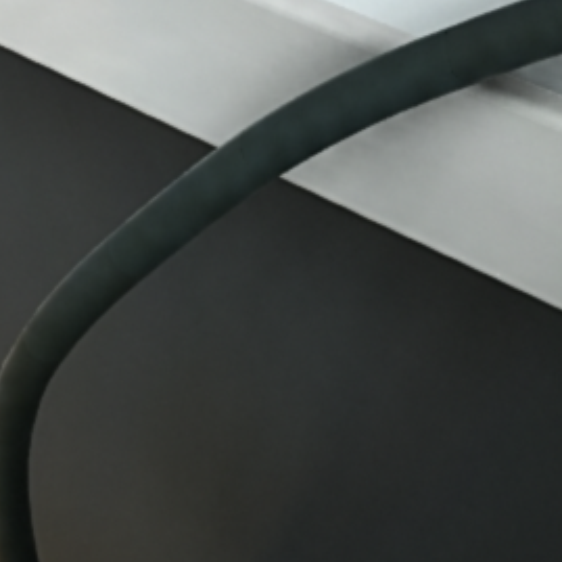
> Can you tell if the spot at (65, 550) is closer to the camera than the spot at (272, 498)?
No.
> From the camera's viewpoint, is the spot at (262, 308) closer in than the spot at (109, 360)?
Yes.
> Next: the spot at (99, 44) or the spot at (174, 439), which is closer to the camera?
The spot at (99, 44).
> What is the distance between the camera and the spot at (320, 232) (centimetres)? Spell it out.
Forty-one centimetres.
